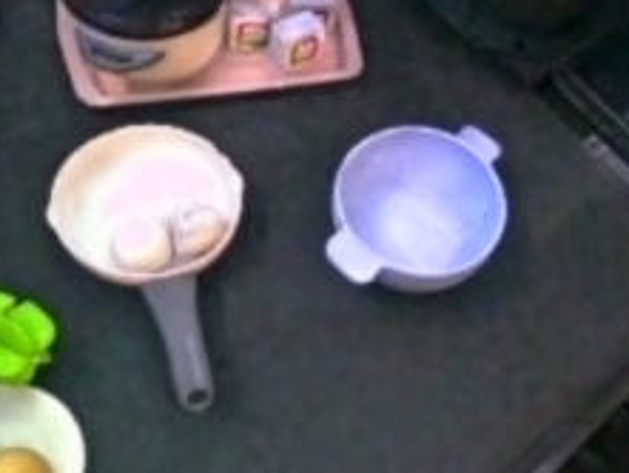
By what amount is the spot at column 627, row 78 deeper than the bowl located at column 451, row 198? About 9.4 cm
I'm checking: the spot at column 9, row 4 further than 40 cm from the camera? Yes
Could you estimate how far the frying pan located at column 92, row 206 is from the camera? About 56.5 cm
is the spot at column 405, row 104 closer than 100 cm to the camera Yes
